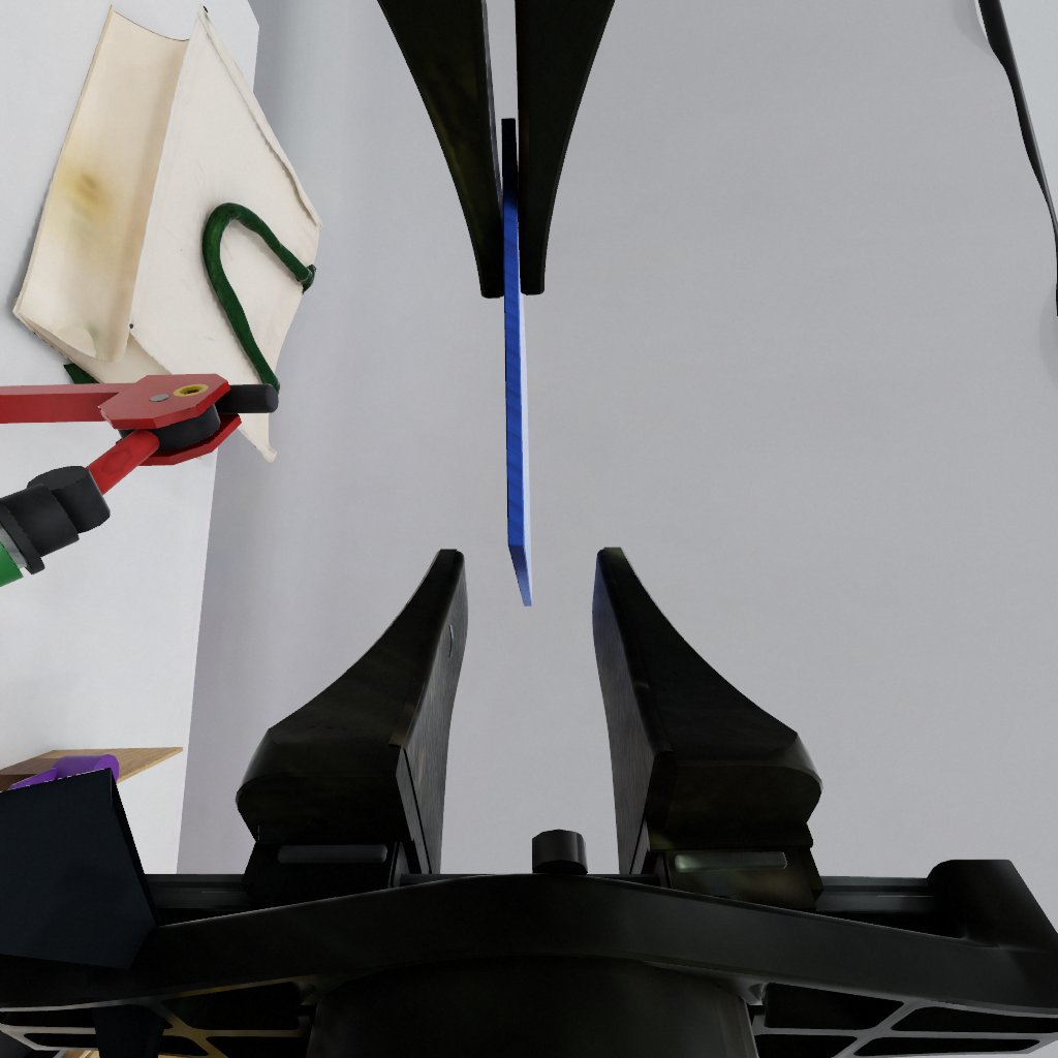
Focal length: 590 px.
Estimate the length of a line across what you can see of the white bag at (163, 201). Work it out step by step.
Actual size ≈ 25.9 cm
Opposite edges: (54, 168), (317, 248)
Apparent size = √((317 − 54)² + (248 − 168)²) = 275 px
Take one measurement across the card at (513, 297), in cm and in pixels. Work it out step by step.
Actual size ≈ 12.4 cm
Opposite edges: (509, 117), (520, 590)
Apparent size = √((520 − 509)² + (590 − 117)²) = 473 px
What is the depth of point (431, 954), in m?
0.062
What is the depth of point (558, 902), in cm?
6.5
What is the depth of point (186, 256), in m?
0.474
